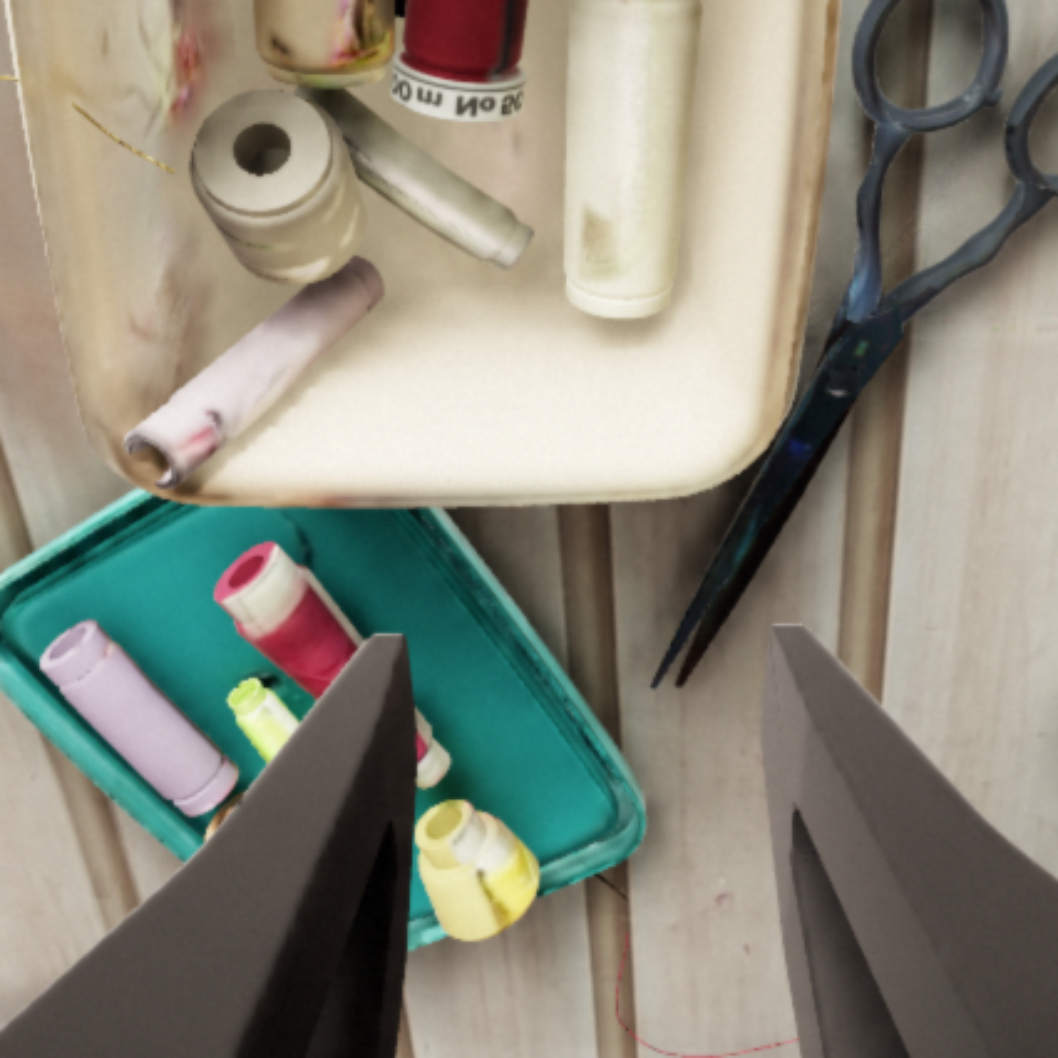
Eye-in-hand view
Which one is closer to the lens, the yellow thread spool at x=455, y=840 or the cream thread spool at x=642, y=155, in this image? The cream thread spool sits closer.
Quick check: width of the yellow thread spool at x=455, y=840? It's about 0.8 in across.
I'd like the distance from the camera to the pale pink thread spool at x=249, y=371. The depth is 7.6 in.
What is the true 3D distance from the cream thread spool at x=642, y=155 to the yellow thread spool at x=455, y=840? Roughly 5.7 in in a straight line.
